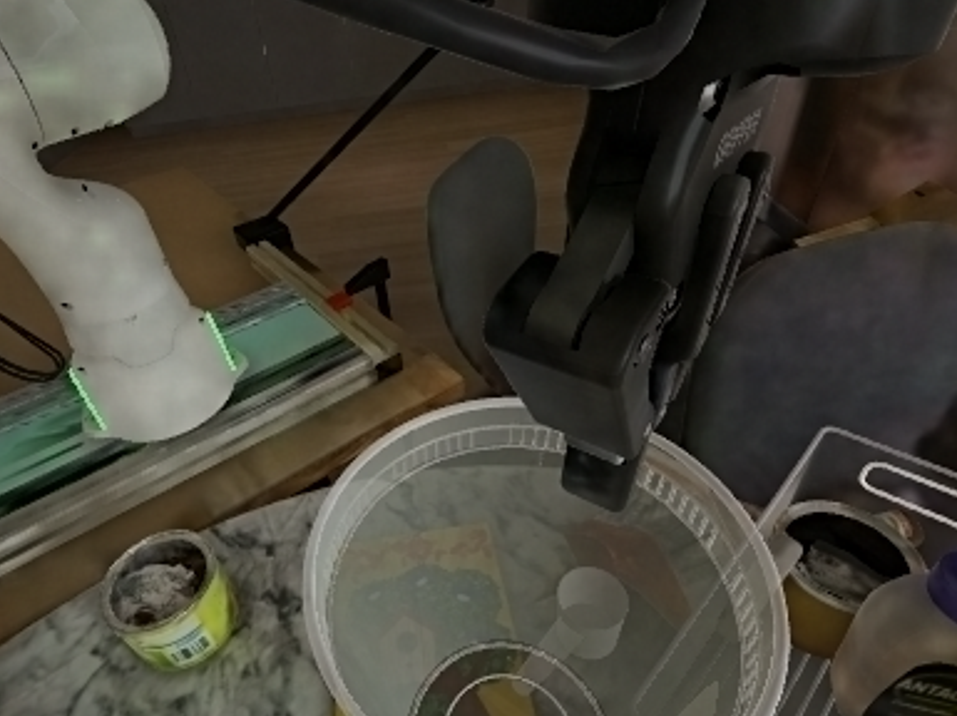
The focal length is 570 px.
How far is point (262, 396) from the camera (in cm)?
64.9
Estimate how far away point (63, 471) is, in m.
0.593
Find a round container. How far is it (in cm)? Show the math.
Pixel: (125, 582)
Endpoints: (125, 552), (219, 646)
Size in the image = √((219 - 125)² + (646 - 552)²) = 133 px
True size ≈ 10.3 cm
Depth = focal length · true size / size in the image = 570 · 10.3 / 133 = 44.1 cm
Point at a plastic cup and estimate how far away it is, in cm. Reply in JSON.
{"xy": [461, 518], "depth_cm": 21.1}
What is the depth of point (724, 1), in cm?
8.4
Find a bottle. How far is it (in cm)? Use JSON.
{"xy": [891, 640], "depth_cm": 29.5}
